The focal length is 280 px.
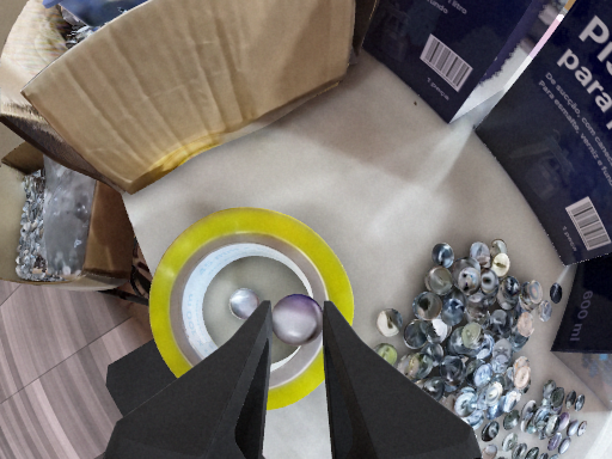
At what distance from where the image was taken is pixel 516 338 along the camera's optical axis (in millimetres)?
169

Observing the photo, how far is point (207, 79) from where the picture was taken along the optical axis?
0.147 meters

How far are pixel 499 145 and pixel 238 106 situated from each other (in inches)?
9.22

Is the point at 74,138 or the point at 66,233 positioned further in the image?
the point at 66,233

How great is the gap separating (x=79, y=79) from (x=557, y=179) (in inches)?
13.66

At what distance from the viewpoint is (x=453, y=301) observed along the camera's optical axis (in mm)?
183

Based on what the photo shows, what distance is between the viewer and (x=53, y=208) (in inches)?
11.97

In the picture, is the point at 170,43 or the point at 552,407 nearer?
the point at 170,43

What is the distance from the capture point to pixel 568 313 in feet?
0.593

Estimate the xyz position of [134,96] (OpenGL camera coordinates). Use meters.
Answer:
(-0.099, 0.077, -0.128)

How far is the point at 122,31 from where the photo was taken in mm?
92

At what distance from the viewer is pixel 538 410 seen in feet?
0.498

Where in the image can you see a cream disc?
(497, 261)

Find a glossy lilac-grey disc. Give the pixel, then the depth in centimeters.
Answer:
(294,326), 10.6 centimeters

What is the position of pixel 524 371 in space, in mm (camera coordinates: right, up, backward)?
(178, -116, -160)

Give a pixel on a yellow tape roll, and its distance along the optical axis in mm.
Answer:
[212,254], 161 mm

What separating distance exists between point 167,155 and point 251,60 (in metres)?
0.098

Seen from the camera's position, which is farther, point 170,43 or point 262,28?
point 262,28

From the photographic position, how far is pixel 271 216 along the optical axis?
0.164 metres

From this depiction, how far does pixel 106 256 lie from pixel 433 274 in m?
0.388
